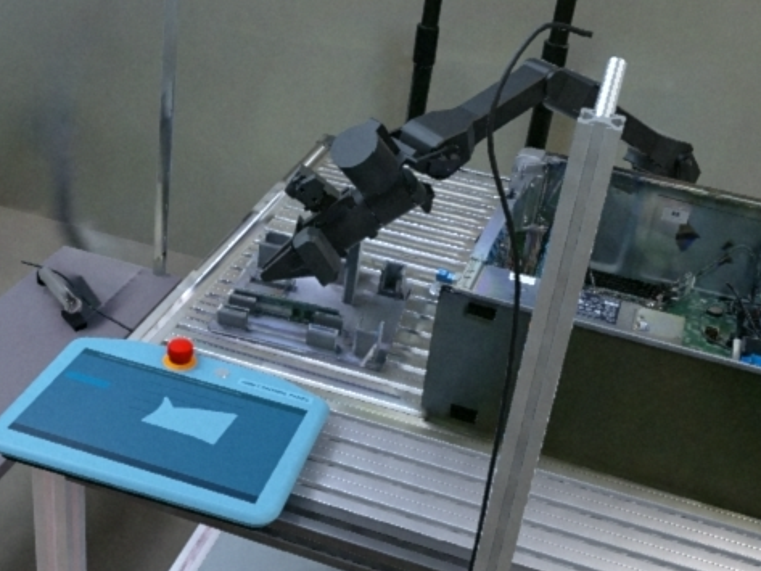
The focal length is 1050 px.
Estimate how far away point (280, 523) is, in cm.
100.2
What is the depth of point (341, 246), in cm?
122.5
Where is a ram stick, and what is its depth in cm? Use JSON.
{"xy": [304, 312], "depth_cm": 127.8}
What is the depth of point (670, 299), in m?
1.392
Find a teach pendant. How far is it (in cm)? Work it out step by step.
Pixel: (89, 402)
Opposite edges: (34, 381), (305, 460)
Size in the image = sqrt((305 - 34)**2 + (460 - 381)**2) = 282 px
Actual size ~ 29.8 cm
Distance = focal length * actual size / size in the image = 1050 * 29.8 / 282 = 111.0 cm
